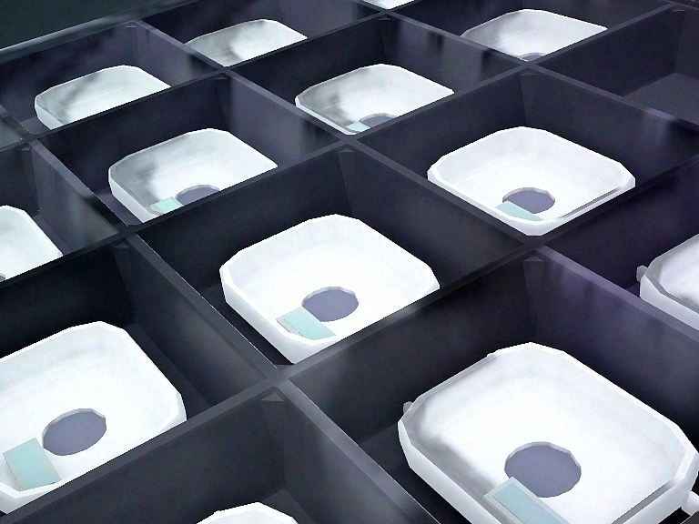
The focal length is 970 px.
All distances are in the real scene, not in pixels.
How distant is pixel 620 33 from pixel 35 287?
0.18 metres

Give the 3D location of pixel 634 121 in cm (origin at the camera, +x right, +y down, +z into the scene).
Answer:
(7.3, -3.6, 24.7)

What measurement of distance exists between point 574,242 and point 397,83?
123mm

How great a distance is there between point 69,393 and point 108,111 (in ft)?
0.35

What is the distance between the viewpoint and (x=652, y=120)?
0.24 metres

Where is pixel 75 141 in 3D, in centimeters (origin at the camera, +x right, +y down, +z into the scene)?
(-7.9, -3.5, 27.7)

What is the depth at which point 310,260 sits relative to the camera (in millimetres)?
236

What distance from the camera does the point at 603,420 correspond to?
7.04 inches

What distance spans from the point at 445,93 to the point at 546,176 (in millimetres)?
49

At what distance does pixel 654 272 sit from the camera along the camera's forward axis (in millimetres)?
204

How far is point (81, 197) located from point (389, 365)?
99 millimetres

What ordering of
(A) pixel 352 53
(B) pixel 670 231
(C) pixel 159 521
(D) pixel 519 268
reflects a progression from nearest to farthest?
(C) pixel 159 521 < (D) pixel 519 268 < (B) pixel 670 231 < (A) pixel 352 53

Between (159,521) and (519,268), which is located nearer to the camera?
(159,521)

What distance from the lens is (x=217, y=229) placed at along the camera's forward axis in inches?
9.20

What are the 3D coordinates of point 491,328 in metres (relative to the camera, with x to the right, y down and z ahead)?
(0.029, 0.014, 0.198)

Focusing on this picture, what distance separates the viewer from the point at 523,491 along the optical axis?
165mm

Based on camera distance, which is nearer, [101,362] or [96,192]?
[101,362]

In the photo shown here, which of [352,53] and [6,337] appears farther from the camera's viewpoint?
[352,53]

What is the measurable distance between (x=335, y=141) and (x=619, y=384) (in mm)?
101

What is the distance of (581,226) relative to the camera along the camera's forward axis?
205mm

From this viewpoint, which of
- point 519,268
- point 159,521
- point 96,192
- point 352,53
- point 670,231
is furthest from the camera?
point 352,53

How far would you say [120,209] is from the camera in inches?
10.78

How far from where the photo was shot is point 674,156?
239 mm
